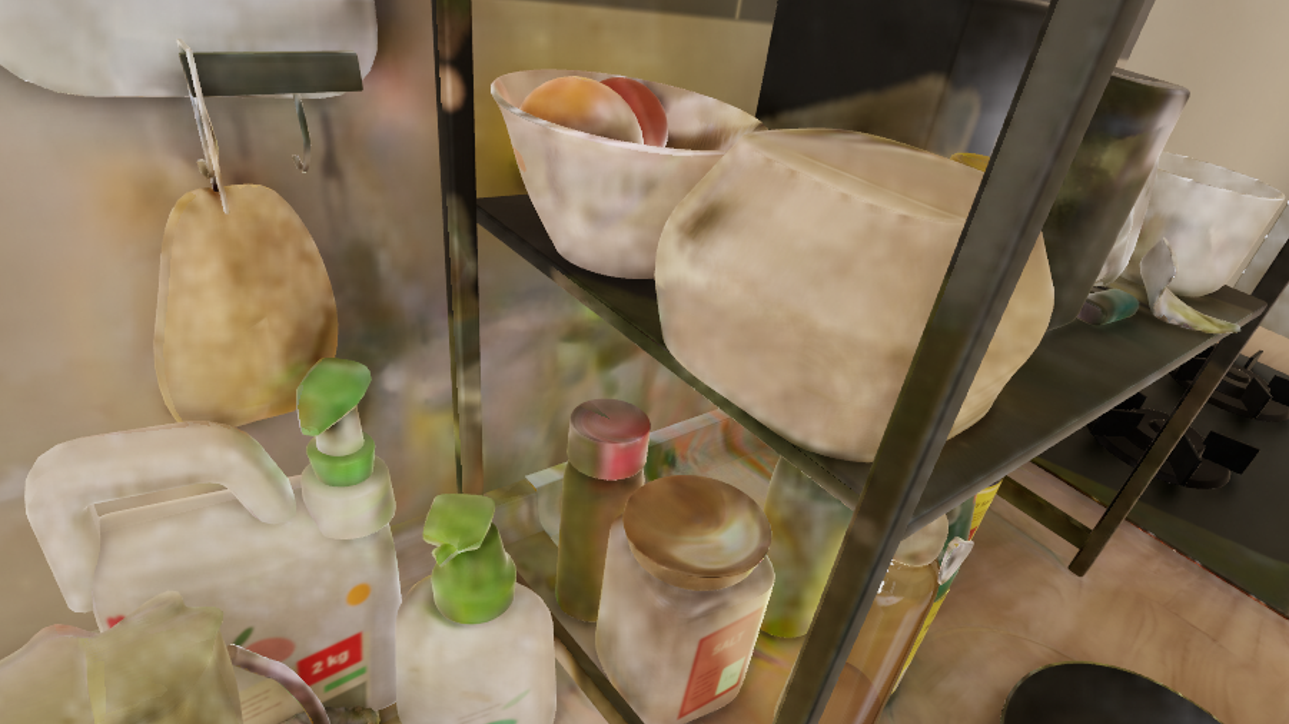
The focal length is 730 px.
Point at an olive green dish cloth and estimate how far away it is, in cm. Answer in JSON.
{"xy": [152, 706], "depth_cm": 28.7}
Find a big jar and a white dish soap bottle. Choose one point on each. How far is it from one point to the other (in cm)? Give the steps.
Big jar: pixel (698, 633), depth ≈ 45.6 cm
White dish soap bottle: pixel (492, 686), depth ≈ 43.8 cm
Difference across the image ≈ 12.5 cm
Depth difference = 45.6 − 43.8 = 1.8 cm
Straight-line distance = √(difference across the image² + depth difference²) = √(12.5² + 1.8²) = 12.6 cm
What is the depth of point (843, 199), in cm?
25.8
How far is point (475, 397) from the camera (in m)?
0.497
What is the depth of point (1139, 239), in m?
0.515
